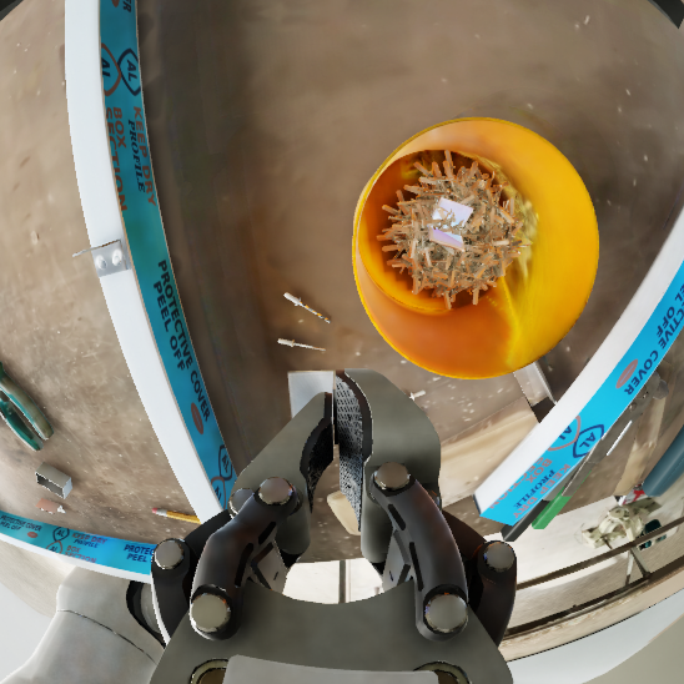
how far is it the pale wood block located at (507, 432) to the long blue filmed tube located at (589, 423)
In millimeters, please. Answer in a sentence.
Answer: The distance from the pale wood block located at (507, 432) to the long blue filmed tube located at (589, 423) is 70 millimetres.
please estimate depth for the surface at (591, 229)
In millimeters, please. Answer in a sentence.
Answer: Seen from the camera, the surface at (591, 229) lies at a depth of 137 millimetres.
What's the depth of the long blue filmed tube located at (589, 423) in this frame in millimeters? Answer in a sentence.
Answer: The z-distance from the camera to the long blue filmed tube located at (589, 423) is 227 millimetres.
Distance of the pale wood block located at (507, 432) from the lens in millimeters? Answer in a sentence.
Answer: The estimated depth of the pale wood block located at (507, 432) from the camera is 269 millimetres.
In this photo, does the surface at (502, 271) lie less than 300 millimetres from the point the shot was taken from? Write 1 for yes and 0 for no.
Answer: 1
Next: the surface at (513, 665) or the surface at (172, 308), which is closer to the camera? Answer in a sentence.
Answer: Between the surface at (513, 665) and the surface at (172, 308), the one that comes first in depth is the surface at (172, 308).
